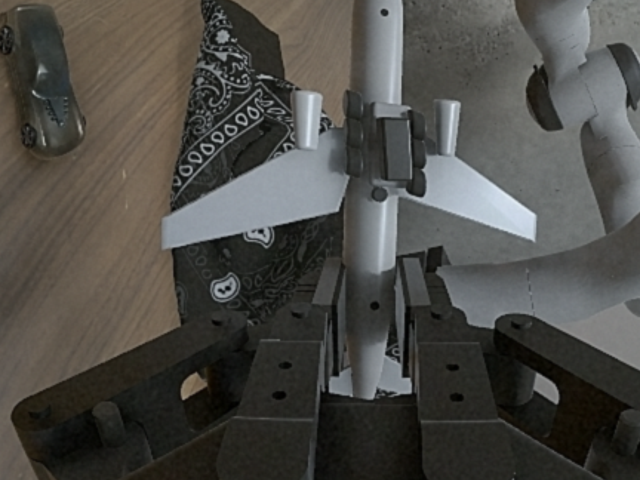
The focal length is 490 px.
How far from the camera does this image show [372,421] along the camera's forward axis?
7.9 cm

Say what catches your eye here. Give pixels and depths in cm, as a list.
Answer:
- toy airplane (412, 168): 13.5 cm
- toy car (49, 82): 20.4 cm

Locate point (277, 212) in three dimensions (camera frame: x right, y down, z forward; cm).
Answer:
(-1.2, -0.8, 14.0)

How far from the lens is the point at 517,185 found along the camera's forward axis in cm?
114.8

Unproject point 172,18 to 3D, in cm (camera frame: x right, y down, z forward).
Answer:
(-11.1, -15.8, 32.0)

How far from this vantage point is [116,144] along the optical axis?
0.869 feet

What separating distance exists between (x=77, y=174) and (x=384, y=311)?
0.184m

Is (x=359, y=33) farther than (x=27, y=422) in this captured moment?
Yes

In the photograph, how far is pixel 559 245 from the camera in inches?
49.01

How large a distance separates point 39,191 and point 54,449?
0.588 ft

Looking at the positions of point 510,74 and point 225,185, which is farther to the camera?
point 510,74

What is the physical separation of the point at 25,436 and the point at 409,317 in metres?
0.091

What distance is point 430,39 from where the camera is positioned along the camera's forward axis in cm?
95.1

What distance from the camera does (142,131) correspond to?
11.24 inches

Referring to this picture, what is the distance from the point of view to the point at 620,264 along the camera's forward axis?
0.562m

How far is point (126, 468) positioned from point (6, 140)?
19.1 cm

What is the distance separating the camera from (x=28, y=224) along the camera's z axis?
0.681 ft

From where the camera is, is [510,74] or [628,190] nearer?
[628,190]
